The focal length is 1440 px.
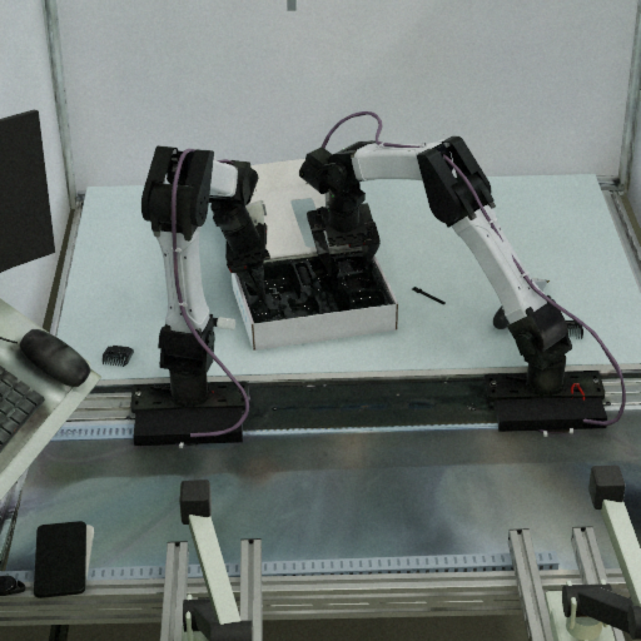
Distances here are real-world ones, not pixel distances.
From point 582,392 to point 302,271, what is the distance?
601mm

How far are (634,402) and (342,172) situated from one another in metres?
0.646

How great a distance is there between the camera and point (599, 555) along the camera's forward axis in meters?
2.080

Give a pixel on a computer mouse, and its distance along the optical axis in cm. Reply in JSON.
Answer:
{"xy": [51, 352], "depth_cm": 196.9}

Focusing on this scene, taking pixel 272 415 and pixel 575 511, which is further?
pixel 272 415

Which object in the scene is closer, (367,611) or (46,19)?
(367,611)

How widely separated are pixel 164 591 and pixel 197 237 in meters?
0.580

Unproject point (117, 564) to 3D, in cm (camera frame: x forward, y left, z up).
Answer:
(217.1, 30.6, -36.6)

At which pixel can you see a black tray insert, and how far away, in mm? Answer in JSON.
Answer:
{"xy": [294, 297], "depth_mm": 2723}

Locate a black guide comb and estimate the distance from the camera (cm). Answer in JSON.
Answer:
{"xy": [120, 352], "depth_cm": 260.0}

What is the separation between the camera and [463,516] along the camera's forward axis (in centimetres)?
224.7

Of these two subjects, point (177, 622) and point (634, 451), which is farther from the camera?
point (634, 451)

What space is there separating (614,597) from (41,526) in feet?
2.843

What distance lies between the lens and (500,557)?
213.0 centimetres

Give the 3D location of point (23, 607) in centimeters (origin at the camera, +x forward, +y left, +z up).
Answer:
(207.9, 42.8, -41.4)

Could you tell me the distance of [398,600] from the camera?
2082mm

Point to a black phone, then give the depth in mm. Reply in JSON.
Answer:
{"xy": [64, 548], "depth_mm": 2132}

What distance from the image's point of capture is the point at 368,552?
2.184 metres

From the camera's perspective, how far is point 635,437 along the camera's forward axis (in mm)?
2399

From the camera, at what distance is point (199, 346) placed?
238.9cm

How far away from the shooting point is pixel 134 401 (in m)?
2.456
